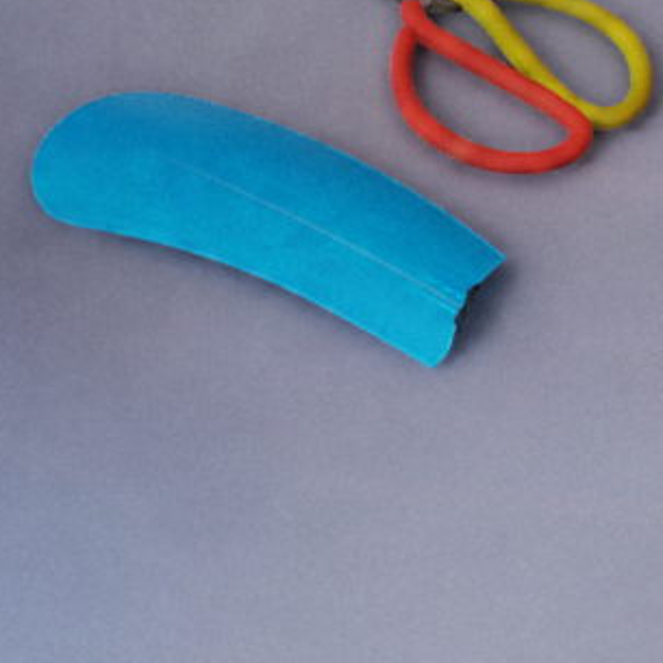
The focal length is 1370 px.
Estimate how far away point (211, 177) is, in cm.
47.7
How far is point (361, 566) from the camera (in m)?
0.407
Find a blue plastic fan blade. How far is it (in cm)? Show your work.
Location: (411, 303)
Edges: (54, 127), (475, 294)
Size in the image = sqrt((475 - 54)^2 + (294 - 127)^2) = 453 px
Physical size ≈ 16.3 cm
Depth = focal length * physical size / size in the image = 1370 * 16.3 / 453 = 49.3 cm
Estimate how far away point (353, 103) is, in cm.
52.6
